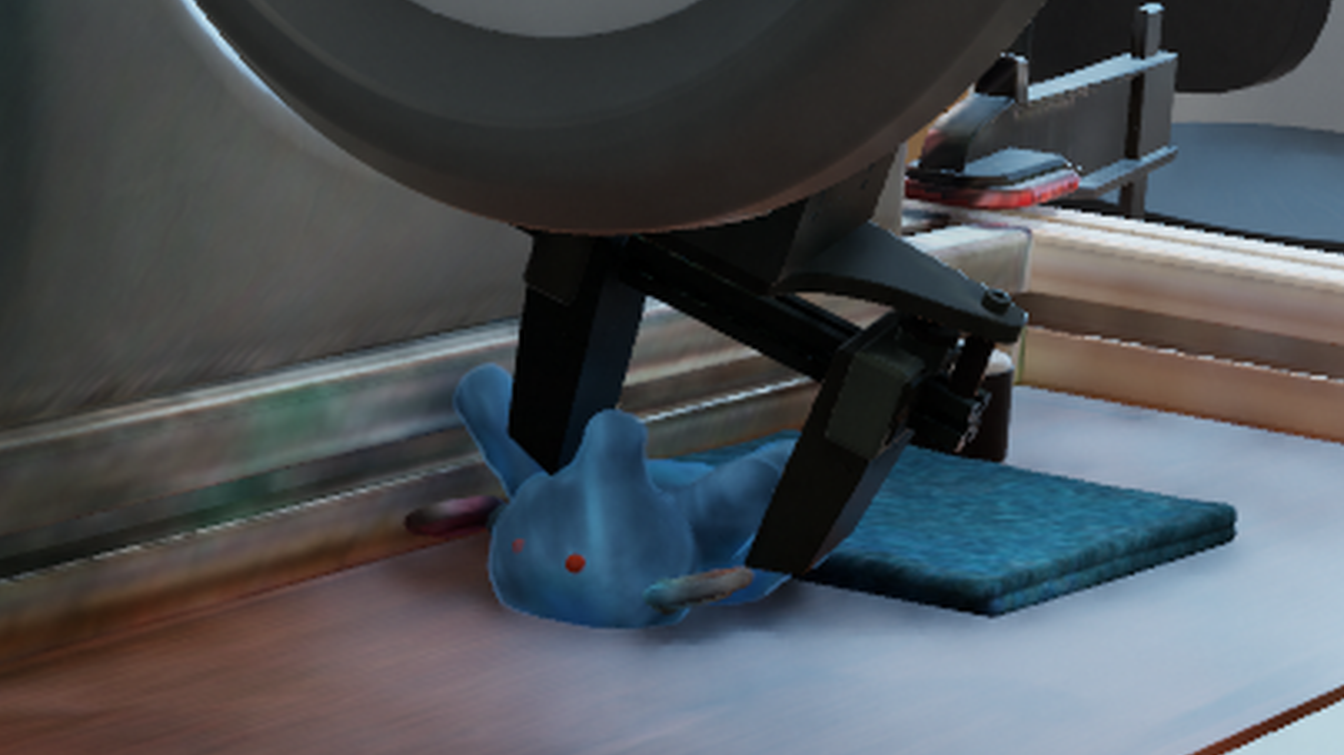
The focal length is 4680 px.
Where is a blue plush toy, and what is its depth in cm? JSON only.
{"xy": [590, 570], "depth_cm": 85.8}
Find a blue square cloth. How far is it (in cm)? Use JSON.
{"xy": [1096, 530], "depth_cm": 94.3}
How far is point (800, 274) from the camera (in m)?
0.823
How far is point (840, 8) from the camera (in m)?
0.653
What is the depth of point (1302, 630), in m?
0.911
